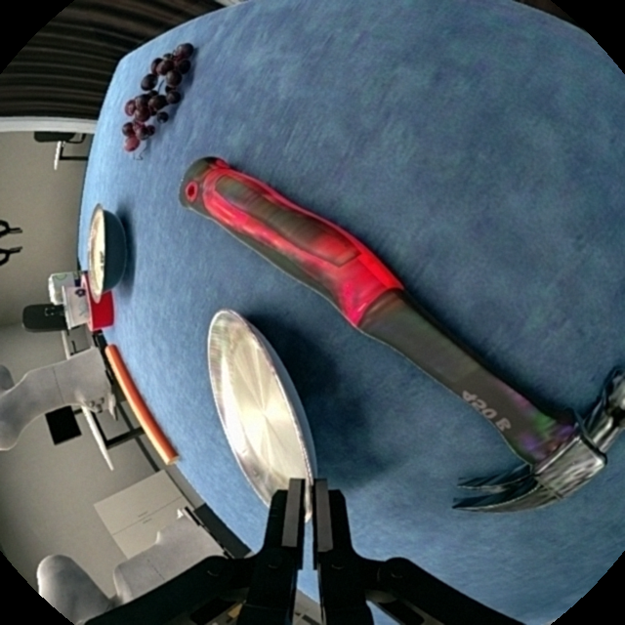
What depth would a depth sensor at the camera report for the silver metal plate at (236, 366) in centimetres?
18.4 centimeters.
What's the distance to the stick at (117, 364) from the camera position in centimetres?
37.1 centimeters.
Compute the depth of the point at (385, 305) in camera coordinates. Measure in centimetres.
9.7 centimeters.
Kindly provide the distance between the stick at (117, 364) and the silver metal plate at (236, 366). Measure in centimetres.
33.8 centimeters.
Between the point at (473, 305) and the metal bowl at (112, 237), what's closest to the camera?
The point at (473, 305).
I'd like to know the distance between the metal bowl at (112, 237) and the point at (453, 115). Measure in centimetres.
35.3 centimeters.
